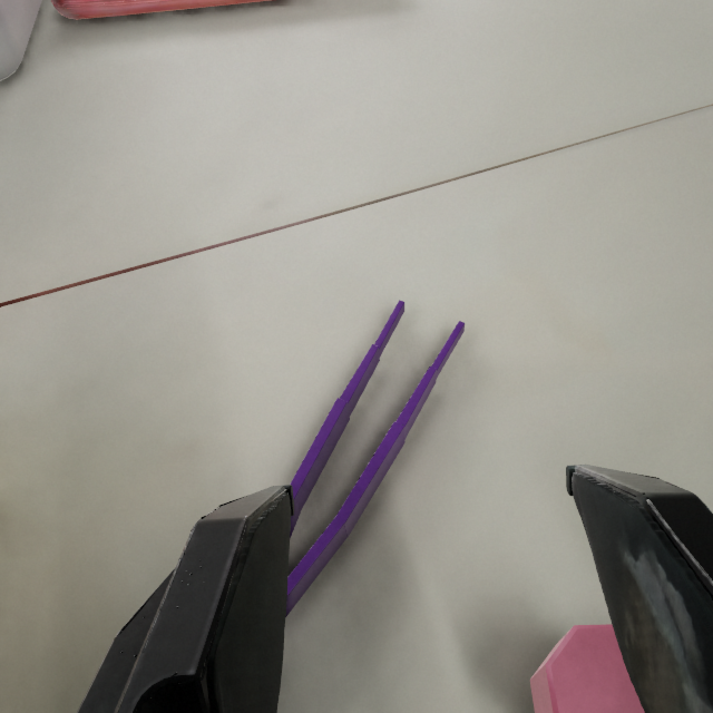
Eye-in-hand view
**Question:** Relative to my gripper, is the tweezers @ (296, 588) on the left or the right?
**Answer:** Left

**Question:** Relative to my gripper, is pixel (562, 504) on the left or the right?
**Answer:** Right

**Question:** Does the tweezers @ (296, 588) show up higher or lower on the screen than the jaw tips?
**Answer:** Lower

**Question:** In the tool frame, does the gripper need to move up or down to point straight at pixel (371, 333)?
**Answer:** Down

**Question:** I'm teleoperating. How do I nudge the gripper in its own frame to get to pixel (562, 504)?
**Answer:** Right by 2.0 inches, then down by 2.0 inches, then forward by 2.9 inches

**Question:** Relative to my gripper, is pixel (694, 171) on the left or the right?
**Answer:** Right

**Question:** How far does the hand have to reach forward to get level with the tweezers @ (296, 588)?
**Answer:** 1.9 inches

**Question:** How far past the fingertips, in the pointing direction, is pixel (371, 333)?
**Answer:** 5.2 inches

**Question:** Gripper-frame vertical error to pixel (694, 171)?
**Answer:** Up by 1.6 inches

